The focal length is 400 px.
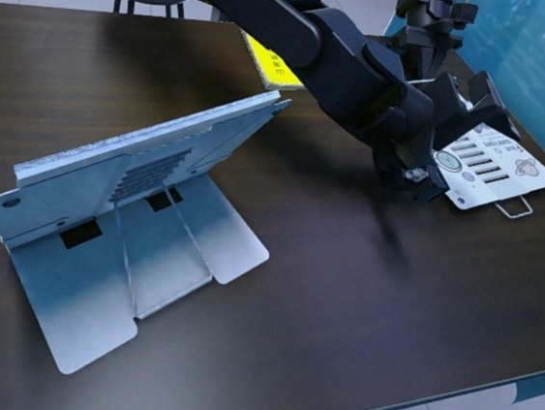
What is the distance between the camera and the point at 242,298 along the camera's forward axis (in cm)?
37.6

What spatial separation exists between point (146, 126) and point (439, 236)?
0.374 m

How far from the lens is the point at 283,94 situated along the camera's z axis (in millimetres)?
581

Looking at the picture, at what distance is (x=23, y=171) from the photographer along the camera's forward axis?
0.184 m

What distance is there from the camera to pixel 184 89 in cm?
53.2

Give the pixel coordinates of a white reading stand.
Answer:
[88,301]

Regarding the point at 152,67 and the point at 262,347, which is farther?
the point at 152,67

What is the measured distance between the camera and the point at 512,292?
46.7 centimetres

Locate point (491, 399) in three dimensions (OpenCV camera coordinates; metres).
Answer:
(0.617, 0.550, 1.203)

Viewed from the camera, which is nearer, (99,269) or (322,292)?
(99,269)

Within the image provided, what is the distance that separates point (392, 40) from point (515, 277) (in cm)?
39.4

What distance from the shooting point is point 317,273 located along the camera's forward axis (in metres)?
0.413

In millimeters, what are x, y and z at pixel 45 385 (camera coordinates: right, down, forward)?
(-169, 134, 292)

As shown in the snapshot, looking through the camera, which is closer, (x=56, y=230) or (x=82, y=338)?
(x=82, y=338)

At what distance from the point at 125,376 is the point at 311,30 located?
1.086ft

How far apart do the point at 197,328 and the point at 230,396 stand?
61 millimetres

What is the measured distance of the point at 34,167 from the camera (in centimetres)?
18.7

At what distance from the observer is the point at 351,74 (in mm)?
369
